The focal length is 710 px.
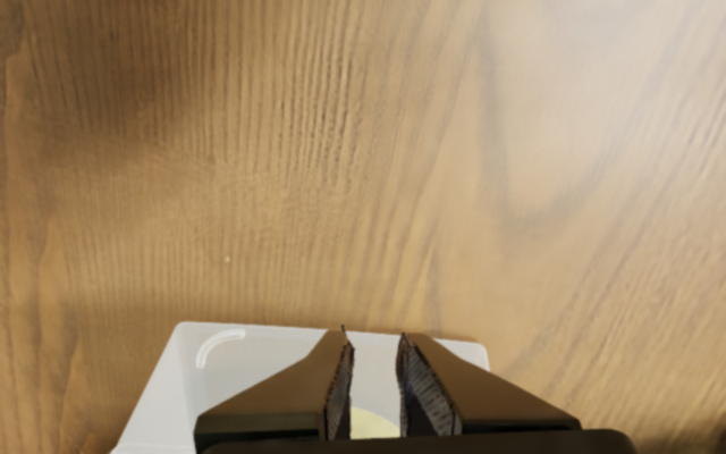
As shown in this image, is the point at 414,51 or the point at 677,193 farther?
the point at 677,193

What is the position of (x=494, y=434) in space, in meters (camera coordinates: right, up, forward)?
(0.021, -0.033, 0.113)

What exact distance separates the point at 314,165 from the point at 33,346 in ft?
0.666

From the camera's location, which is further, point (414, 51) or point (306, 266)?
point (306, 266)

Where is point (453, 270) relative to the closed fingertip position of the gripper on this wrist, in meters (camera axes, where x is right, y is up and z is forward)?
(0.040, 0.013, 0.147)

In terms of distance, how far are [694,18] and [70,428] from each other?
399mm

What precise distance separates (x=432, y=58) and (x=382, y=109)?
1.18 inches

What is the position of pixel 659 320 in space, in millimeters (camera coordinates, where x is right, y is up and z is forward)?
(146, -46, 349)

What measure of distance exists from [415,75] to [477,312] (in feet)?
0.427

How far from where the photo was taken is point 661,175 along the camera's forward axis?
30.4cm

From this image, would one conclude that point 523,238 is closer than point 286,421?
No

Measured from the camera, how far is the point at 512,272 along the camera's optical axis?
1.113 feet

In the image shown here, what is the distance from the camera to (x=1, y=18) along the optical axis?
28.5 centimetres

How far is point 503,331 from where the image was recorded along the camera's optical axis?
14.22 inches

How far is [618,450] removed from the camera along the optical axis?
10.8cm

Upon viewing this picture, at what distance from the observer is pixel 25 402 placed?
421 millimetres

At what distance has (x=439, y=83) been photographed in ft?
0.942

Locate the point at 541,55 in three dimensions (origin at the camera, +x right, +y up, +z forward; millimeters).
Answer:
(70, 67, 277)

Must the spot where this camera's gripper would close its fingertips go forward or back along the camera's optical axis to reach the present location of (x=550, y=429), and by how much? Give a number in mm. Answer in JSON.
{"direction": "back", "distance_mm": 78}

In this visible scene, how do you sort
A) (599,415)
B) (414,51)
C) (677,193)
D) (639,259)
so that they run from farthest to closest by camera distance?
(599,415), (639,259), (677,193), (414,51)

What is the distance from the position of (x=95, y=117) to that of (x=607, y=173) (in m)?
0.223

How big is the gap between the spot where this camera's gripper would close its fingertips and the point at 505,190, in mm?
143

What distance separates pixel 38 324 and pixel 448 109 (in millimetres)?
250

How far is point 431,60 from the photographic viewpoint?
0.282 meters

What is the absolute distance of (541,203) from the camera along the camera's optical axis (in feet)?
1.037

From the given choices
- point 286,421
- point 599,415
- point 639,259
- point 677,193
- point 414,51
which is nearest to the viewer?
point 286,421

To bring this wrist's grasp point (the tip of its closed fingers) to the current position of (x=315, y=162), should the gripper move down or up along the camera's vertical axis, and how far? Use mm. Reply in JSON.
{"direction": "up", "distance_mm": 62}
